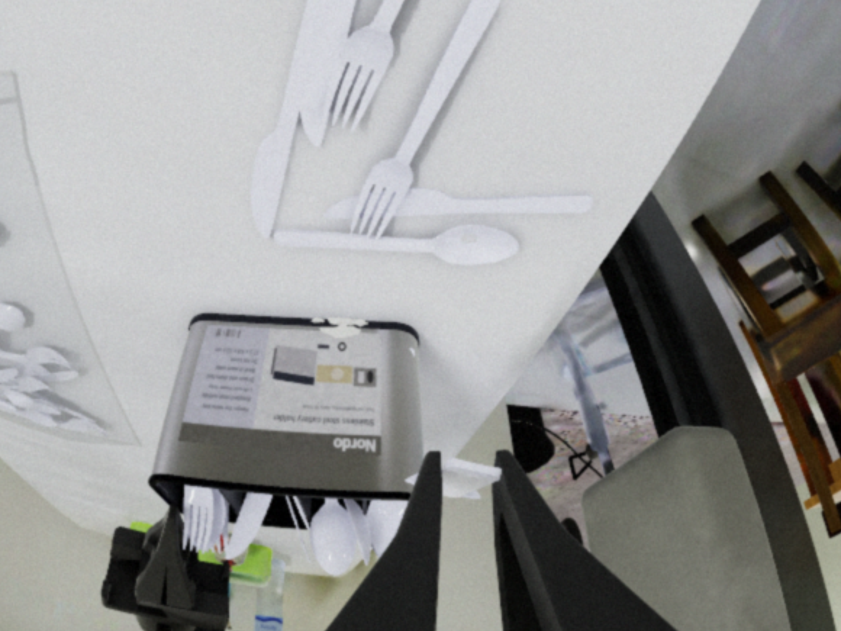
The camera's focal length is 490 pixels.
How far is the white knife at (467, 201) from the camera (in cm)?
29.1
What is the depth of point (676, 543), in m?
0.33
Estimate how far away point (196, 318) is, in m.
0.34
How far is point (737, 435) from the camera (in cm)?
43.8
